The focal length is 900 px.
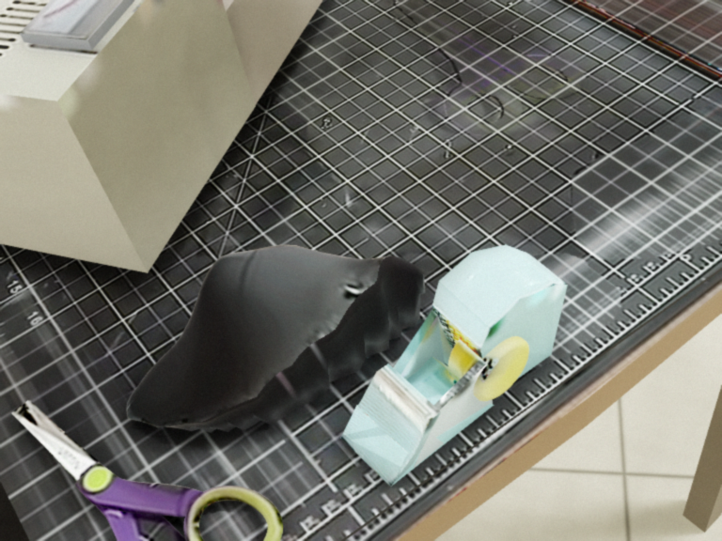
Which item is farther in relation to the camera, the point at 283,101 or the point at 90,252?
the point at 283,101

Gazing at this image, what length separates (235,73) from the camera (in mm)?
444

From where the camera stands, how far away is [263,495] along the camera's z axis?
1.104 ft

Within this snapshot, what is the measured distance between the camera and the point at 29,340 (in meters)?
0.402

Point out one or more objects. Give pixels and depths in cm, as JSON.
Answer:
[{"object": "mint tape dispenser", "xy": [482, 343], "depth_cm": 31.1}]

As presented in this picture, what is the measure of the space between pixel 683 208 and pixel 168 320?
23.4 cm

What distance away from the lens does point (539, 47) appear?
48.9 centimetres

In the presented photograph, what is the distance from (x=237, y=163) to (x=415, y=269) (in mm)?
145

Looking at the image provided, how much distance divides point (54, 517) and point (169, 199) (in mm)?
145

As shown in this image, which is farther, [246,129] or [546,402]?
[246,129]

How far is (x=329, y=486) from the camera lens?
0.335 metres

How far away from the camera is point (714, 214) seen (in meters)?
0.395

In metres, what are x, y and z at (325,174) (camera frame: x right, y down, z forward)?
(-0.017, -0.048, 0.447)

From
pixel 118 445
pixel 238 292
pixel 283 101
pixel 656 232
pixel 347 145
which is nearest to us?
pixel 238 292

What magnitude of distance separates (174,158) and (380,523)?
187mm

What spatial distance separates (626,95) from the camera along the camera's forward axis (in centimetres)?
45.4

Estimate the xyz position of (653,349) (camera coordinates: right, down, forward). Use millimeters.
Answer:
(118, 32, 362)

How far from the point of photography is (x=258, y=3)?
459mm
